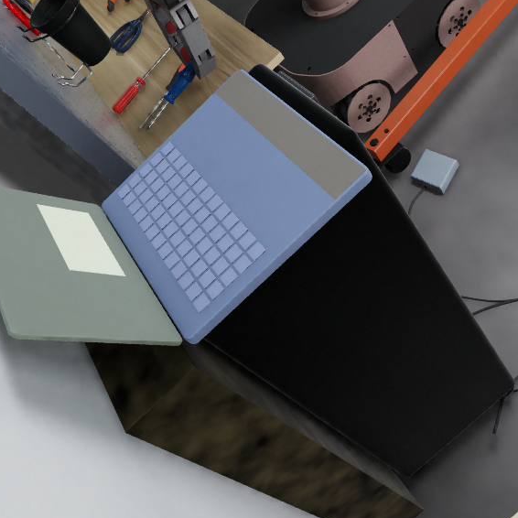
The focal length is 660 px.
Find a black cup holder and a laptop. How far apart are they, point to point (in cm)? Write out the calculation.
Black cup holder: pixel (77, 40), depth: about 110.4 cm
Laptop: pixel (267, 188), depth: about 69.3 cm
Offset across the image: about 41.6 cm
Depth offset = 110.4 - 69.3 = 41.1 cm
Distance = sqrt(offset across the image^2 + depth offset^2) = sqrt(41.6^2 + 41.1^2) = 58.5 cm
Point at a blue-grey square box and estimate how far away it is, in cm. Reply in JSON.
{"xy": [432, 168], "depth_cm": 161.5}
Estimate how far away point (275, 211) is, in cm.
67.2
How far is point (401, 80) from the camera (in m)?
1.733
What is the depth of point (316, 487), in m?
1.015
